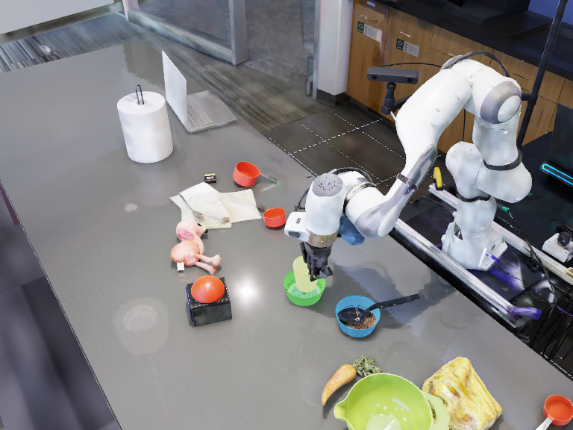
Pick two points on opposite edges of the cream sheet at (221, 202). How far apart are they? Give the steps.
True span ≈ 26.2 cm
Edge pixels: (181, 216), (252, 193)
Apparent span = √((252 - 181)² + (216 - 193)²) = 75 px
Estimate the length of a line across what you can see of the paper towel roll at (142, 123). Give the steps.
True span ≈ 17.2 cm
Edge pixels: (122, 128), (168, 118)
Apparent span = √((168 - 122)² + (128 - 118)²) = 47 px
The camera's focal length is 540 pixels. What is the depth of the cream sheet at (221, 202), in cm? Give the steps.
Depth = focal length × true span / apparent span = 540 × 26.2 / 75 = 188.6 cm
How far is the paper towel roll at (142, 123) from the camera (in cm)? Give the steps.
Depth = focal length × true span / apparent span = 540 × 17.2 / 47 = 197.6 cm
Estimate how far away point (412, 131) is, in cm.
123.5
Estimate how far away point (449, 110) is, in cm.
122.8
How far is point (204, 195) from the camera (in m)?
1.899
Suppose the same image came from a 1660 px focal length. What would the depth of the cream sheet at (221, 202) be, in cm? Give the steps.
Depth = focal length × true span / apparent span = 1660 × 26.2 / 75 = 579.9 cm
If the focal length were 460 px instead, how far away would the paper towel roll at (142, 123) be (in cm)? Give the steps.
Depth = focal length × true span / apparent span = 460 × 17.2 / 47 = 168.3 cm
